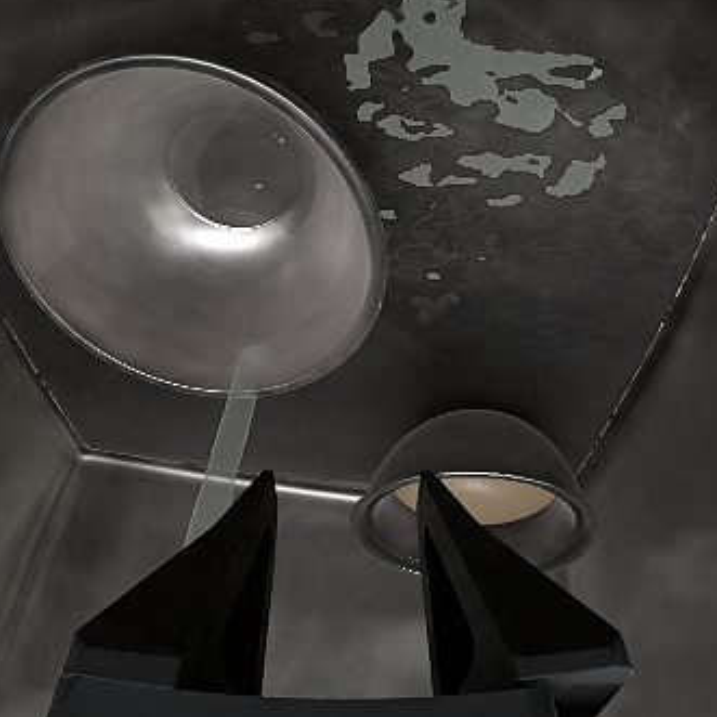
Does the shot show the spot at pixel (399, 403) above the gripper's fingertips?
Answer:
Yes.
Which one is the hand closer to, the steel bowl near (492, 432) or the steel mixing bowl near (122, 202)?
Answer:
The steel bowl.
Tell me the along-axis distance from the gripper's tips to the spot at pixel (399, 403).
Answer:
20.6 cm.
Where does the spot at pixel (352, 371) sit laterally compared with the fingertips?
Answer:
0.4 cm to the right.
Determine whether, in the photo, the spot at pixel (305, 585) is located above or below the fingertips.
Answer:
Below.
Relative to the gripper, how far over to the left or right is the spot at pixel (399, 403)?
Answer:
3.8 cm to the right.
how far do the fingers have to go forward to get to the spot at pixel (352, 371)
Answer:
20.5 cm.
